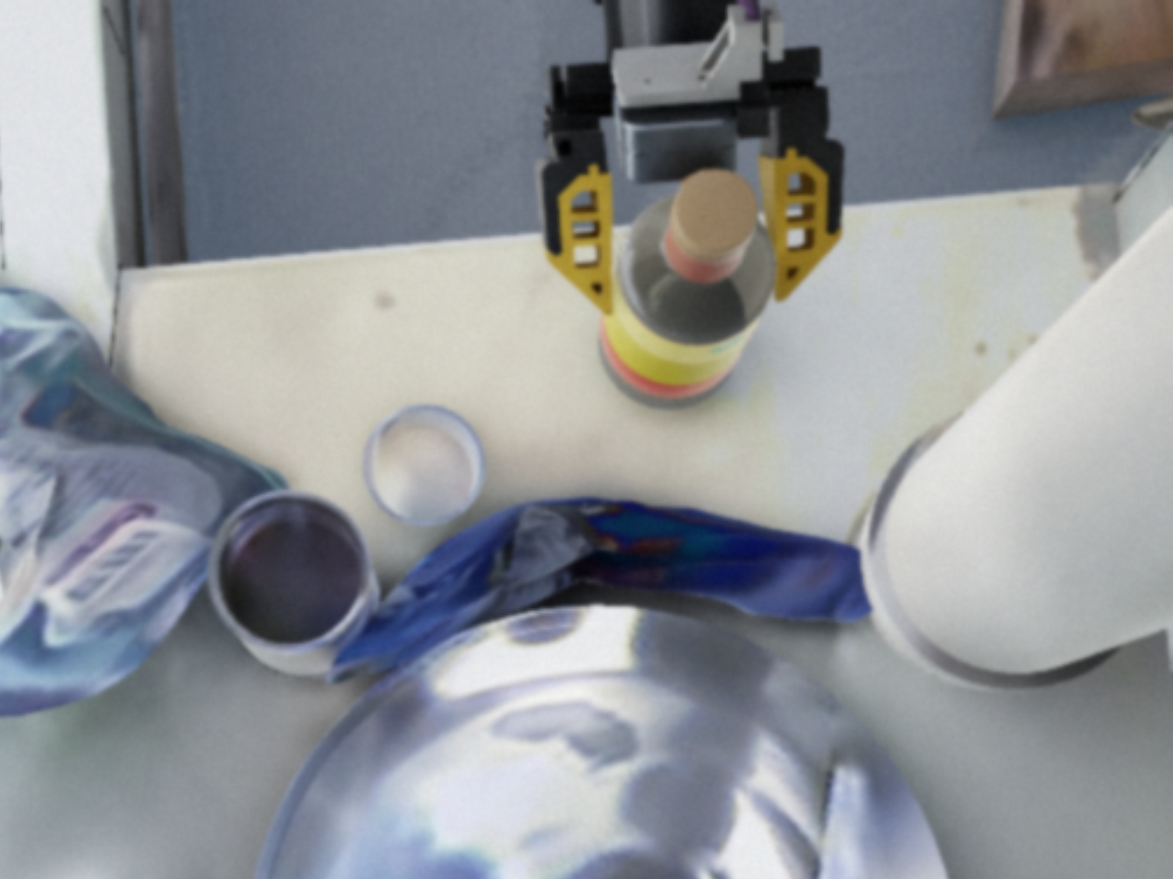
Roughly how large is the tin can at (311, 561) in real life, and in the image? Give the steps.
Real span ≈ 6.5 cm
Edges: (237, 636), (353, 519)
Apparent span = √((353 − 237)² + (636 − 519)²) = 165 px
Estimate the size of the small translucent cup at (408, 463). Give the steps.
Real span ≈ 5.1 cm
Edges: (364, 463), (485, 463)
Apparent span = 485 − 364 = 121 px
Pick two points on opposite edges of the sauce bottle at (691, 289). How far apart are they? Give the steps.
Real span ≈ 6.1 cm
Edges: (618, 257), (760, 320)
Apparent span = √((760 − 618)² + (320 − 257)²) = 155 px
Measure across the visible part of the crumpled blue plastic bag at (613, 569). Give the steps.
Real span ≈ 18.9 cm
Edges: (387, 597), (840, 543)
Apparent span = √((840 − 387)² + (597 − 543)²) = 456 px
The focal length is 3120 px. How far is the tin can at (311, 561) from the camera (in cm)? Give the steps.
Depth = focal length × real span ÷ apparent span = 3120 × 6.5 ÷ 165 = 122.9 cm
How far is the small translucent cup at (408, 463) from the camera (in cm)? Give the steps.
Depth = focal length × real span ÷ apparent span = 3120 × 5.1 ÷ 121 = 131.5 cm
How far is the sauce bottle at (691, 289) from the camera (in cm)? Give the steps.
Depth = focal length × real span ÷ apparent span = 3120 × 6.1 ÷ 155 = 122.8 cm
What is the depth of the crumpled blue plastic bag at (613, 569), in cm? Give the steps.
Depth = focal length × real span ÷ apparent span = 3120 × 18.9 ÷ 456 = 129.3 cm
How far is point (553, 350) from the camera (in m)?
1.346
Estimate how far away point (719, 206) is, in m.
1.113
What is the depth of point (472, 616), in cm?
128.3
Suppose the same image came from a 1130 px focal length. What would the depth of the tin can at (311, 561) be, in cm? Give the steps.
Depth = focal length × real span ÷ apparent span = 1130 × 6.5 ÷ 165 = 44.5 cm
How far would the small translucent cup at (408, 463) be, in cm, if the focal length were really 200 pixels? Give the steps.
Depth = focal length × real span ÷ apparent span = 200 × 5.1 ÷ 121 = 8.4 cm
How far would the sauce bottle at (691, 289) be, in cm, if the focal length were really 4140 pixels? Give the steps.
Depth = focal length × real span ÷ apparent span = 4140 × 6.1 ÷ 155 = 162.9 cm
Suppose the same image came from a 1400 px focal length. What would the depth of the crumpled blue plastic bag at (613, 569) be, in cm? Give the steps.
Depth = focal length × real span ÷ apparent span = 1400 × 18.9 ÷ 456 = 58.0 cm
